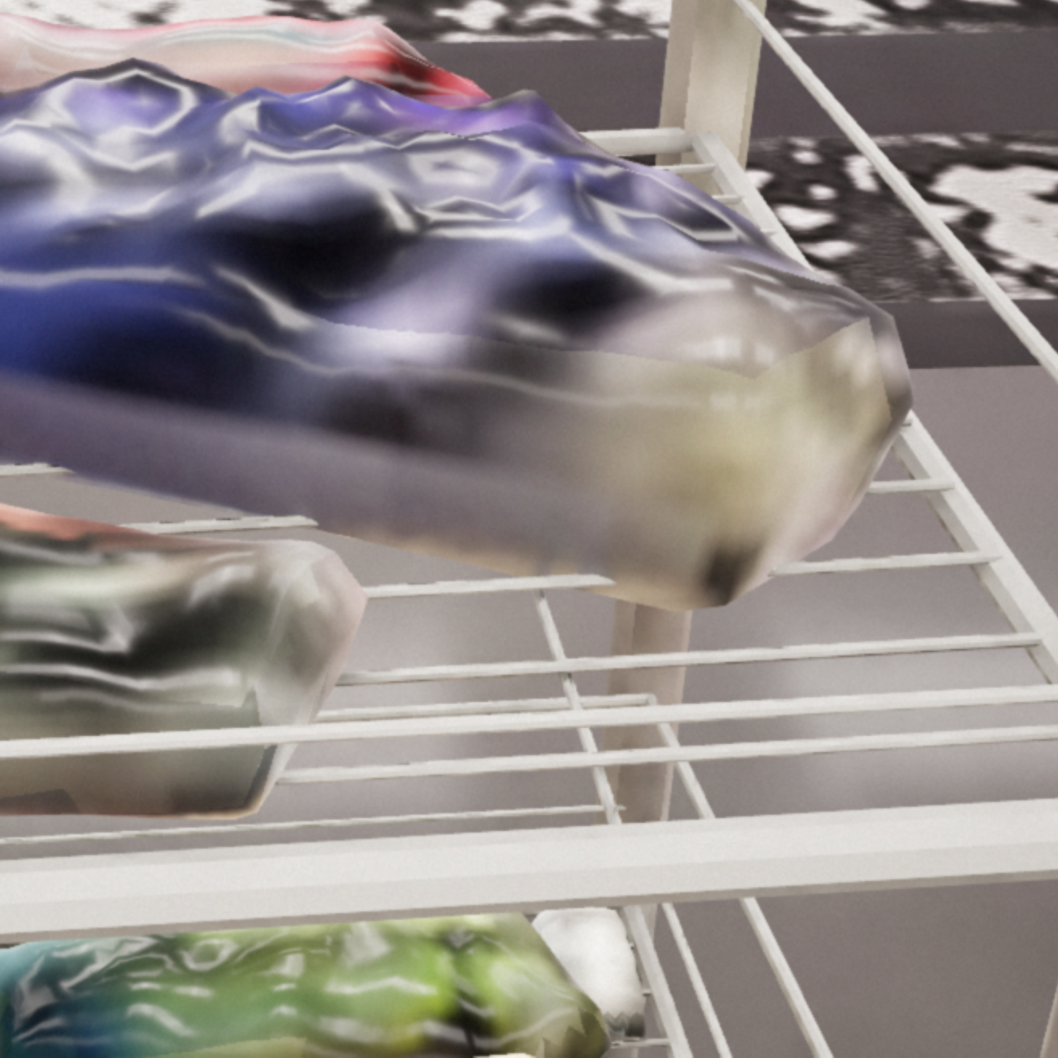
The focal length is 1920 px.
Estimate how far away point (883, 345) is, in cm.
30.9
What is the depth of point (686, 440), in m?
0.293
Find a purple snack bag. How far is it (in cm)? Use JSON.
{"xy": [192, 335], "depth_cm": 31.7}
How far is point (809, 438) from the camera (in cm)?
29.8
